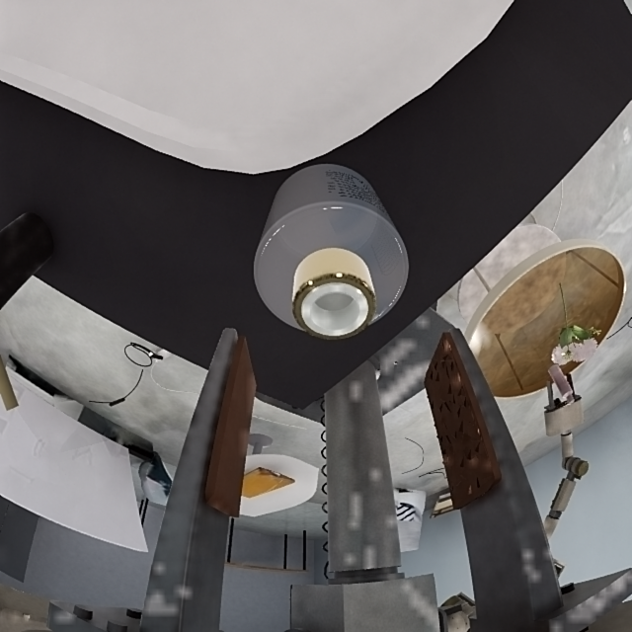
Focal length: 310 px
The estimated depth of pixel (397, 386) from the camera is 99 centimeters.
From where the picture was taken, the translucent blue-grey bottle @ (331, 216) is about 11 centimeters away.
Of pixel (284, 78) and the pale pink flowers @ (575, 332), the shallower in depth is pixel (284, 78).
